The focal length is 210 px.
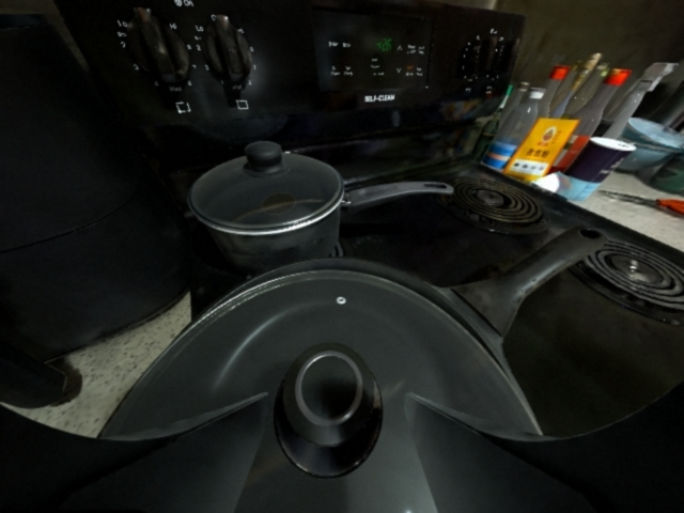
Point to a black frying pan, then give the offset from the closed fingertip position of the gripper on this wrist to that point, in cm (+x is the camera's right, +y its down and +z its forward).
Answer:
(484, 301), offset (13.6, -3.6, 7.9)

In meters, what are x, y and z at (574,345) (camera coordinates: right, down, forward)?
(0.278, 0.107, 0.246)

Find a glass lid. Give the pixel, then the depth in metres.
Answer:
[281,182], 0.240 metres

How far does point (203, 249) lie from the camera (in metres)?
0.330

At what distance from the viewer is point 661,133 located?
0.733m

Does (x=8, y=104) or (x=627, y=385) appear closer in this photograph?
(x=8, y=104)

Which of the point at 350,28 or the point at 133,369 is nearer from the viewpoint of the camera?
the point at 133,369

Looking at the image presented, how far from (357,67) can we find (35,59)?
355 millimetres

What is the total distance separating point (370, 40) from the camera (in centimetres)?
32.7

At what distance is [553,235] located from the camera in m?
0.392

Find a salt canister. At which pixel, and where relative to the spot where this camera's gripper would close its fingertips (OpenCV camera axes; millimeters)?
(590, 172), offset (646, -296, 418)

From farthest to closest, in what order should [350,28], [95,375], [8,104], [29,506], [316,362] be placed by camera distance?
[350,28] → [95,375] → [8,104] → [316,362] → [29,506]

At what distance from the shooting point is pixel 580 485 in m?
0.033

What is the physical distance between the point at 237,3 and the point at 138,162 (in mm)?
234

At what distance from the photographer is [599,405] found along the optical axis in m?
0.205

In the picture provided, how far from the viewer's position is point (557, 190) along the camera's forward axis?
0.491 metres

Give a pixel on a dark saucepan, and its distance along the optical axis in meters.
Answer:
[259, 245], 0.228 meters

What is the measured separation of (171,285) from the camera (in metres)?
0.290

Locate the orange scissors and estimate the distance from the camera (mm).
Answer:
[679,203], 566 mm

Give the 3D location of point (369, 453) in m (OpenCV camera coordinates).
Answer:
(0.013, 0.097, 0.101)

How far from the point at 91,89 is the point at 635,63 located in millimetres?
1860

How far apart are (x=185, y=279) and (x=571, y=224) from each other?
2.360ft
